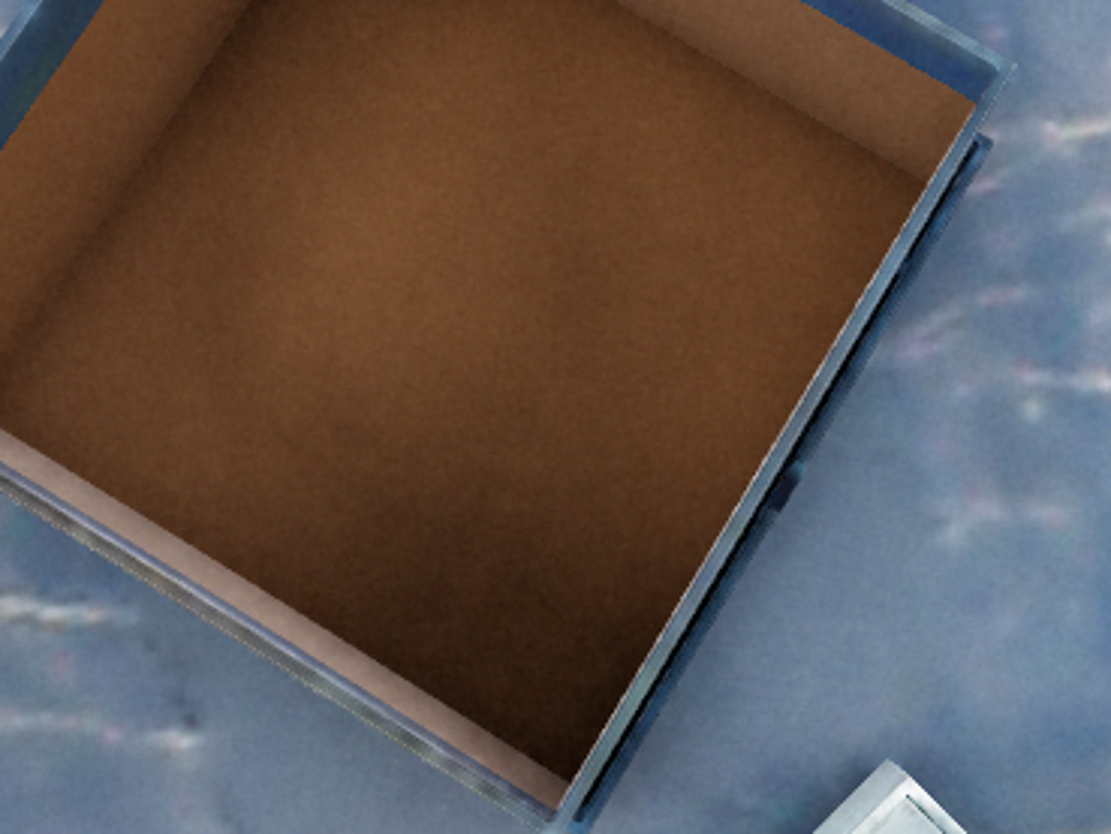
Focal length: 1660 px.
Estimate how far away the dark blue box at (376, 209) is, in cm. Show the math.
Physical size ≈ 16.0 cm
Edges: (28, 0), (785, 454)
Size in the image = √((785 - 28)² + (454 - 0)²) = 883 px
Distance from the camera = focal length · physical size / size in the image = 1660 · 16.0 / 883 = 30.1 cm
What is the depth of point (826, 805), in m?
0.333
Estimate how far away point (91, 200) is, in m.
0.325
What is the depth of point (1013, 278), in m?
0.348
